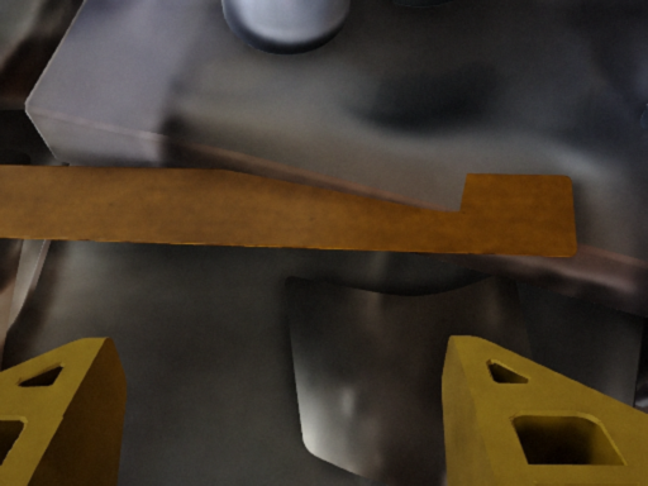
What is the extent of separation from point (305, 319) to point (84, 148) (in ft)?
0.296

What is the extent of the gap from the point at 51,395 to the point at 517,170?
0.490 ft

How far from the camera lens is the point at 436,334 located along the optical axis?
0.204 metres

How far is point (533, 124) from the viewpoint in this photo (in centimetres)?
20.7

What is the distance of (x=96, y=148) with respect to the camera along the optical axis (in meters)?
0.219

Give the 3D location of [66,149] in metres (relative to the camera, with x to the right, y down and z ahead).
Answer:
(-0.085, -0.031, 0.226)

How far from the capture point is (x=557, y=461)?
0.093 metres

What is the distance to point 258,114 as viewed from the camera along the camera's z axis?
0.207 m

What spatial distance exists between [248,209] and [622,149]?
0.112 meters

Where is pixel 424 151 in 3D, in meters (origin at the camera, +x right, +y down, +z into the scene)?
(0.030, -0.027, 0.203)

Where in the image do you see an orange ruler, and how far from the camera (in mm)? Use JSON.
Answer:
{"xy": [538, 229], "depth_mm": 189}

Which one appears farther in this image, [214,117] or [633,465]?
[214,117]

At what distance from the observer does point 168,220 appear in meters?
0.203

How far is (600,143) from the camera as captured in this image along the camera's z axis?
0.205 metres

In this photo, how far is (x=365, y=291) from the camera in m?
0.213

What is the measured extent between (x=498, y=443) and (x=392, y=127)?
0.138 metres

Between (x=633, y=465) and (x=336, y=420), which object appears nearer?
(x=633, y=465)

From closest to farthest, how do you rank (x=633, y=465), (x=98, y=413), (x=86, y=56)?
(x=633, y=465)
(x=98, y=413)
(x=86, y=56)
